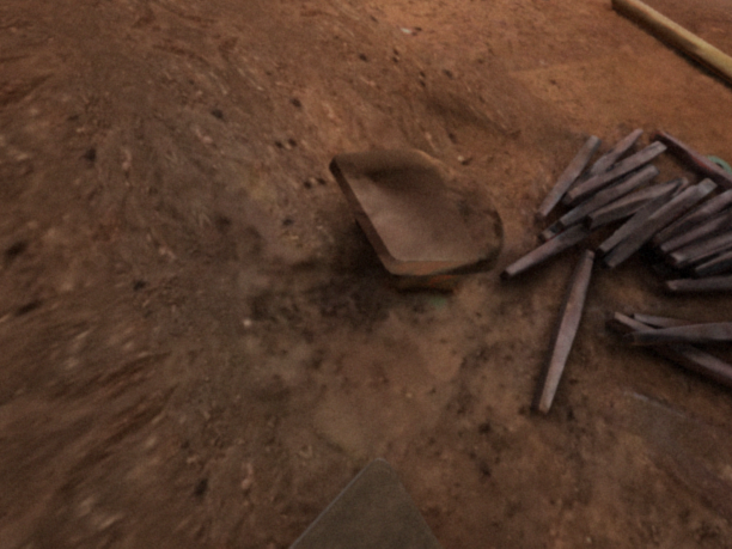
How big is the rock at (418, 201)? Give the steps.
True size ≈ 15.1 cm
Opposite edges: (392, 149), (458, 282)
Size in pixels = √((458 - 392)² + (282 - 149)²) = 148 px
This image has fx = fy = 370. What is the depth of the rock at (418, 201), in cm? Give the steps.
Depth = focal length × true size / size in pixels = 370 × 15.1 / 148 = 37.8 cm
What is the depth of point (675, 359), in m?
0.412
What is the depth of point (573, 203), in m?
0.487
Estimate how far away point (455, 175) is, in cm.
37.3
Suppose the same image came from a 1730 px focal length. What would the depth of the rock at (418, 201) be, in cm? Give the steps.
Depth = focal length × true size / size in pixels = 1730 × 15.1 / 148 = 176.5 cm
